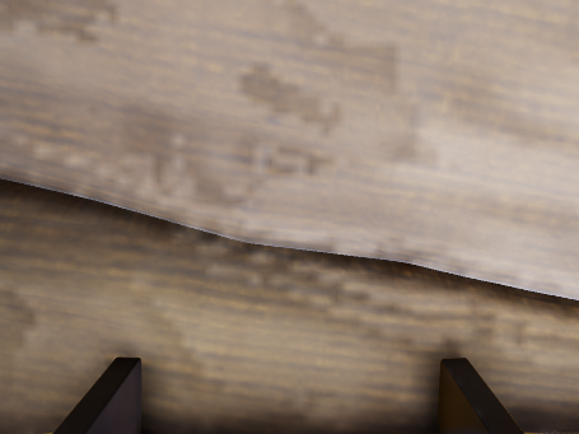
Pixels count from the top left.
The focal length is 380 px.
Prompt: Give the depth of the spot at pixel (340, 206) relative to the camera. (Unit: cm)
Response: 10 centimeters

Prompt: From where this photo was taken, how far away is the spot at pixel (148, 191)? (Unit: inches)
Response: 4 inches

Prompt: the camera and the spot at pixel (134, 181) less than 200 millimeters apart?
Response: yes

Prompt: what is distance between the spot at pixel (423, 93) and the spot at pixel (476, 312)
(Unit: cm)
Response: 7 centimeters

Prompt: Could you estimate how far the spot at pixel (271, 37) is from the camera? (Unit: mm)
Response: 92 millimeters

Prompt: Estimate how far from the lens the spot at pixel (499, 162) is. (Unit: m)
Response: 0.10 meters

